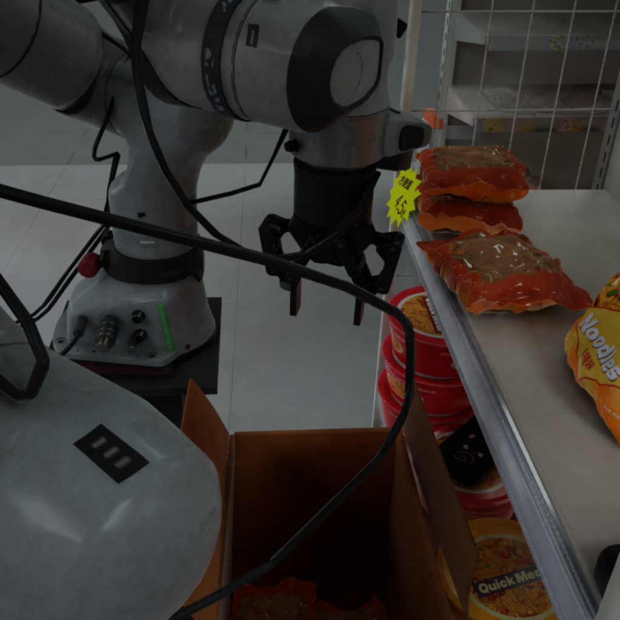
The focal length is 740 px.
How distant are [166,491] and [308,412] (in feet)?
5.45

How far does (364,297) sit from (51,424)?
0.16 metres

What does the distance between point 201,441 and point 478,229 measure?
16.02 inches

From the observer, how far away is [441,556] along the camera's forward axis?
869mm

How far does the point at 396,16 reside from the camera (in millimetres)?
593

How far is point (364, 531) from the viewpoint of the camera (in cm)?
108.1

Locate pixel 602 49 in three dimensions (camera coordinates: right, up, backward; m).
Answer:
(0.846, 0.753, -2.131)

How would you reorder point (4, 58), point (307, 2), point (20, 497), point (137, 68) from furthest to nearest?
point (4, 58)
point (307, 2)
point (137, 68)
point (20, 497)

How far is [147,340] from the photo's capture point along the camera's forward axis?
3.243ft

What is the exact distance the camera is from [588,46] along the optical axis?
83.76 inches

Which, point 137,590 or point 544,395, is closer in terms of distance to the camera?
point 137,590

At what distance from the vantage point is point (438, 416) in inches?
42.58

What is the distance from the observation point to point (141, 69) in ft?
1.85

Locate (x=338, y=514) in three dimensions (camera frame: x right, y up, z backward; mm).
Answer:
(40, -295, -1059)

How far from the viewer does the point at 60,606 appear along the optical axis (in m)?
0.28

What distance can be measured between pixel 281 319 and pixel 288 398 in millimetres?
384

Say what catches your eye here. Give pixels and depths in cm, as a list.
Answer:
- food packet [501, 261]: 78.5 cm

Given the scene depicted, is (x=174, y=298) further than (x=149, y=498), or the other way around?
(x=174, y=298)
